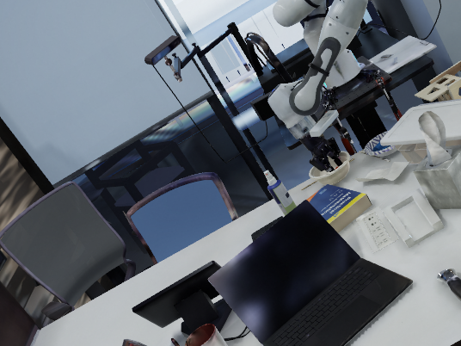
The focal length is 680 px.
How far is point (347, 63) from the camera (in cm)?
252.5
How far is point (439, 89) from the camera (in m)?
2.200
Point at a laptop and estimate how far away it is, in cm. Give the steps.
Pixel: (282, 293)
Endpoints: (252, 332), (352, 248)
Size in pixels = √((352 - 252)² + (332 - 248)²) = 131 px
True size ≈ 34.2 cm
Depth = focal length · true size / size in pixels = 680 · 34.2 / 131 = 177.5 cm
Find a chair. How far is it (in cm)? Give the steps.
Pixel: (70, 225)
Endpoints: (29, 274), (110, 222)
Size in pixels = √((110 - 29)² + (274 - 222)²) = 96 px
True size ≈ 42.8 cm
Depth = focal length · true size / size in pixels = 680 · 42.8 / 96 = 303.2 cm
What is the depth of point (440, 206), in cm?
182.8
